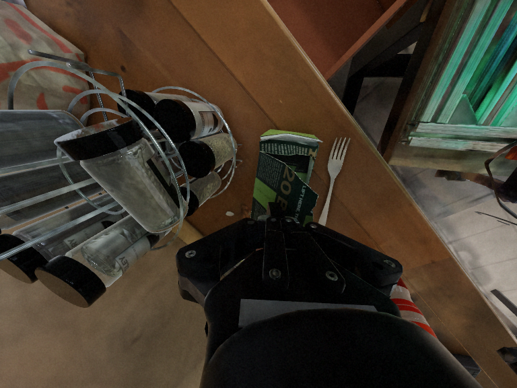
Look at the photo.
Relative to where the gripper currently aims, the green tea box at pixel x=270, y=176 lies 0 centimeters to the left and 3 centimeters up.
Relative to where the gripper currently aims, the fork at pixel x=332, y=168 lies 11 centimeters to the right and 3 centimeters up.
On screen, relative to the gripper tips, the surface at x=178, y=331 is lower.
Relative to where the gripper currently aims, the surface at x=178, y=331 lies 15 centimeters to the left and 24 centimeters down.
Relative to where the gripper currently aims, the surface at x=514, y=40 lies 32 centimeters to the right and 19 centimeters up.
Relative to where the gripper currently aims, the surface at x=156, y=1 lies 15 centimeters to the left and 25 centimeters up.
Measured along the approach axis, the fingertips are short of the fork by 10 centimeters.
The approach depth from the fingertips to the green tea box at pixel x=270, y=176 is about 2 centimeters.
